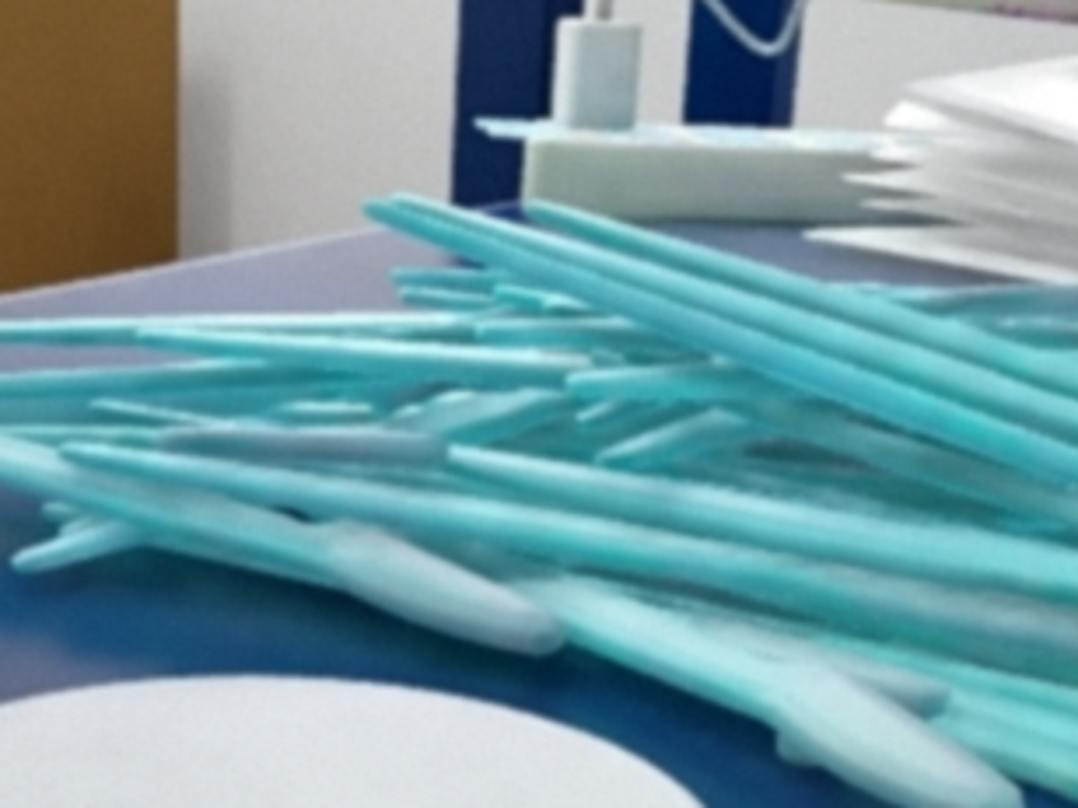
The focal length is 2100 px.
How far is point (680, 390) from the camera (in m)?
0.278
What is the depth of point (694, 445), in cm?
30.2
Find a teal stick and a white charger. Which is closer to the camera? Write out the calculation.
Teal stick: at (222, 526), depth ~ 29.0 cm
White charger: at (607, 96), depth ~ 80.4 cm
Compare the depths: 29.0 < 80.4
Closer to the camera: teal stick
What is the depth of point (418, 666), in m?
0.267
